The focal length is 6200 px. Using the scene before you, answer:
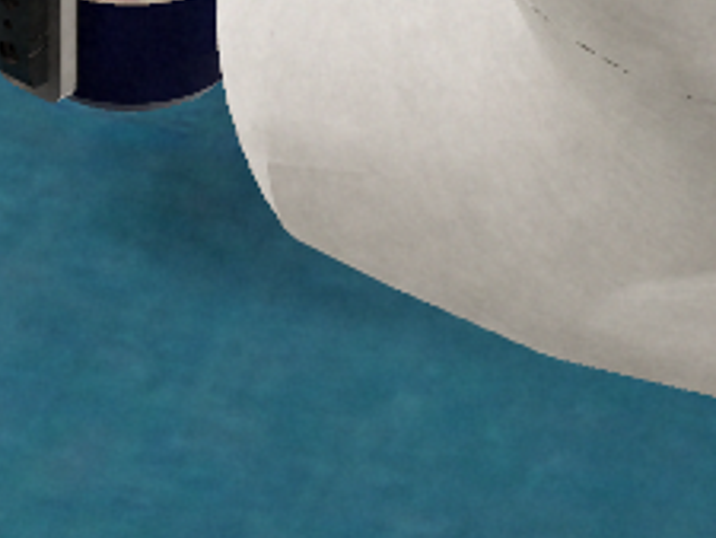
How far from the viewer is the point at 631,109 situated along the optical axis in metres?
0.807

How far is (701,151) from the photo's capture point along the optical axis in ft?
2.653

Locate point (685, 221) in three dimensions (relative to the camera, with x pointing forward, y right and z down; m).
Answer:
(0.863, 0.046, -0.007)

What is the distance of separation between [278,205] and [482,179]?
0.064 m

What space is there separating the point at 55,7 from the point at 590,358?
0.534 m

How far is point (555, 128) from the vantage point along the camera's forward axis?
0.881 meters

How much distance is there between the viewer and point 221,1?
3.217 ft

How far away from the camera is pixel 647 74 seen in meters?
0.776

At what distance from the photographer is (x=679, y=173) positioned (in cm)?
83.2

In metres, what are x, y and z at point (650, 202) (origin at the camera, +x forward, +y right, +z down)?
(0.867, 0.041, -0.009)

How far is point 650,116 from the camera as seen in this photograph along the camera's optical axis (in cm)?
80.2

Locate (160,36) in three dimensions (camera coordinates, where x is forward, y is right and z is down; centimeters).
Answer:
(150.1, -4.8, -5.6)

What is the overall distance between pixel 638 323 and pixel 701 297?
0.062 feet

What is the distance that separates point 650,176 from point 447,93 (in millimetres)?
76

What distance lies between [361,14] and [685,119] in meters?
0.155

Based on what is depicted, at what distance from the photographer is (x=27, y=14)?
1488 millimetres

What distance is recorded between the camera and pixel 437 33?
92.0 cm
